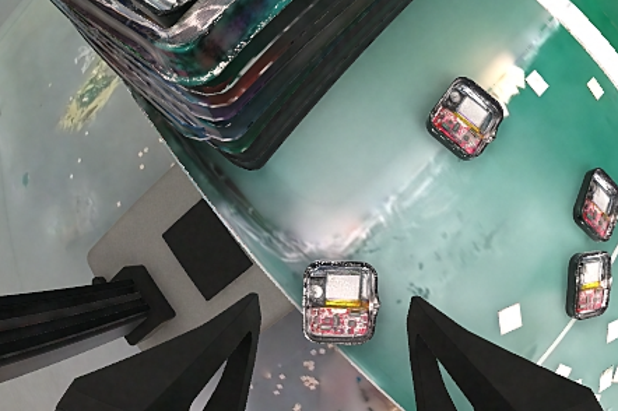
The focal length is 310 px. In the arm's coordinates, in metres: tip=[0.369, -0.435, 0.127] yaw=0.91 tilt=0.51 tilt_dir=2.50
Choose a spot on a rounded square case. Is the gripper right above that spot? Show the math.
Rounded square case: at (329, 297)
Going straight down, the gripper lands at: (334, 288)
Gap right in the image ≈ -0.003 m
Gap up in the image ≈ -0.005 m
Image right, in the arm's axes = (cos(yaw), sin(yaw)) = (cos(0.91), sin(0.91)) = (0.614, 0.790)
Image up, in the arm's axes = (-sin(yaw), cos(yaw)) = (-0.790, 0.614)
Move = gap right × image right + gap up × image up = -0.003 × (0.614, 0.790) + (-0.005) × (-0.790, 0.614) = (0.002, -0.005) m
Target = tip + move = (0.369, -0.435) + (0.002, -0.005) = (0.371, -0.440) m
Distance to move = √(0.002² + (-0.005)²) = 0.005 m
Lined up (within 0.02 m)? 0.005 < 0.02, so yes
